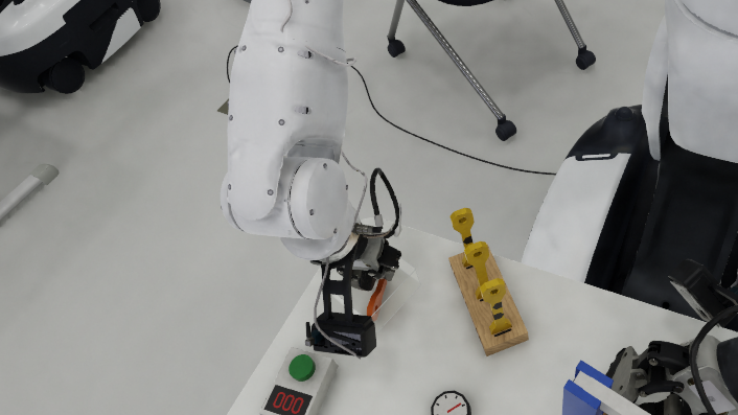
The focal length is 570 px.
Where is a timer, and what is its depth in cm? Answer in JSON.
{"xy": [307, 383], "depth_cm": 68.9}
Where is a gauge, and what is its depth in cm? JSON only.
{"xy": [450, 411], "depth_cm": 65.1}
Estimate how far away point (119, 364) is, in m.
1.52
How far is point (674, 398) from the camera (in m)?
0.56
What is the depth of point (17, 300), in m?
1.69
